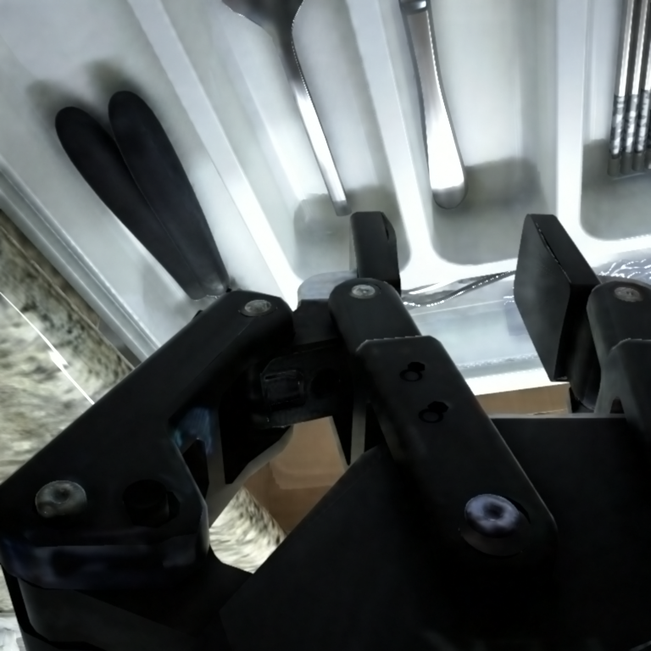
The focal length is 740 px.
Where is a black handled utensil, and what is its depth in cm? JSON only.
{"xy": [125, 165], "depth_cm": 32.0}
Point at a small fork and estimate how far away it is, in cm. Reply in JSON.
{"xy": [457, 292], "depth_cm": 41.0}
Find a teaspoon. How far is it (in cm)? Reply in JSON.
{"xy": [280, 15], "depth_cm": 27.0}
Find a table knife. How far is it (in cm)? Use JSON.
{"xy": [425, 50], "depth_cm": 28.2}
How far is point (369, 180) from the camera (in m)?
0.347
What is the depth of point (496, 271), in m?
0.354
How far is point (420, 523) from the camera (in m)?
0.081
